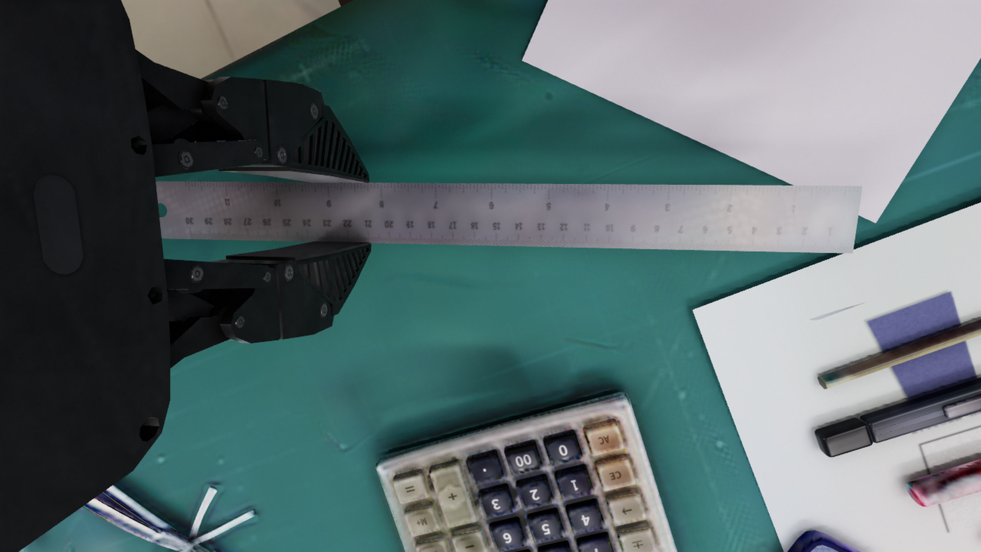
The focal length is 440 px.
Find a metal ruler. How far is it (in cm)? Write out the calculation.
Location: (213, 205)
Edge pixels: (166, 215), (857, 219)
Span in pixels = √((857 − 166)² + (219 − 215)²) = 691 px
Real span ≈ 31.1 cm
Depth = focal length × real span ÷ span in pixels = 440 × 31.1 ÷ 691 = 19.8 cm
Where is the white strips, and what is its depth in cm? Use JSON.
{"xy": [201, 512], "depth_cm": 29.5}
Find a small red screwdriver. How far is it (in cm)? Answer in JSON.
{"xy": [948, 480], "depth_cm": 23.5}
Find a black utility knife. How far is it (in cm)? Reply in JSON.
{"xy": [957, 396], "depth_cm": 22.8}
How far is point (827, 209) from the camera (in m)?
0.182
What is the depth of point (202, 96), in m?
0.106
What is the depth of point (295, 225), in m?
0.208
